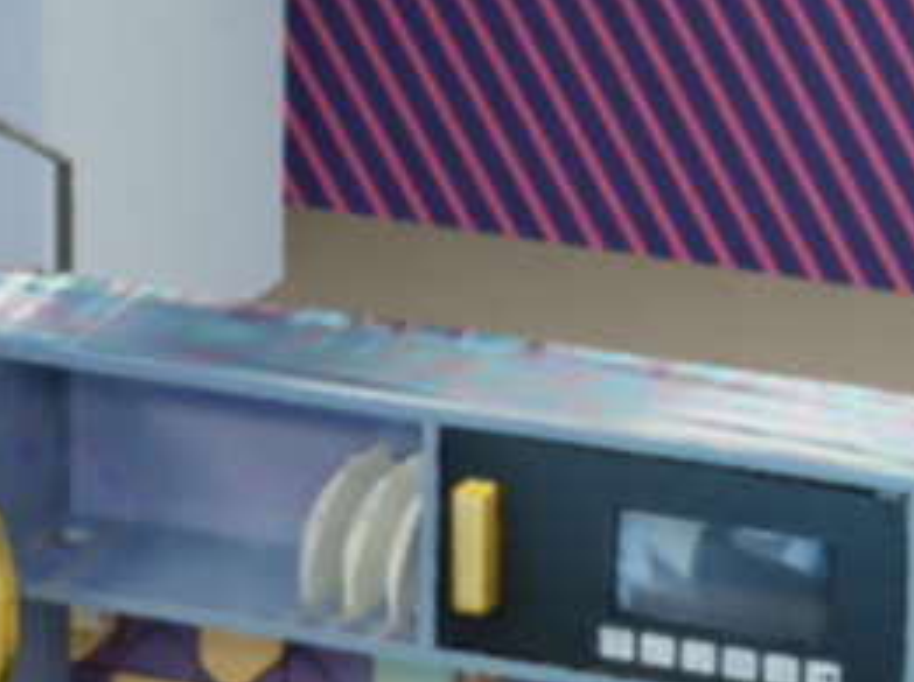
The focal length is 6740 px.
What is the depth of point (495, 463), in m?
3.440
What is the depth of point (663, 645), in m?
3.439
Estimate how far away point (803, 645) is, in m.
3.414
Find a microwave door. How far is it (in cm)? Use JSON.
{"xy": [705, 582], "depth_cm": 342.9}
